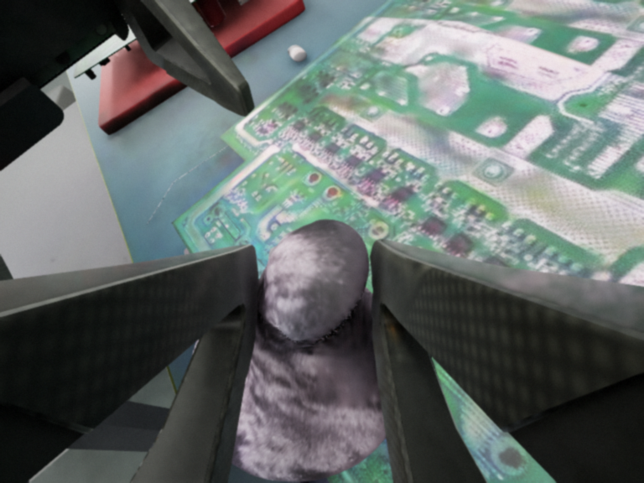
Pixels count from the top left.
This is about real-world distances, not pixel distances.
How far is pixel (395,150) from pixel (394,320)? 153 millimetres.
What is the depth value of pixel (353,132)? 216 millimetres.
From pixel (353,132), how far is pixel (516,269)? 195 millimetres.
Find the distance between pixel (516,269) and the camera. 34 millimetres.
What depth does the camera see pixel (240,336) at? 60 millimetres.
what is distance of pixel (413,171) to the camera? 183 millimetres.
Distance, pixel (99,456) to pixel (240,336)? 1477 millimetres.
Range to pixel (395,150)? 196 millimetres.
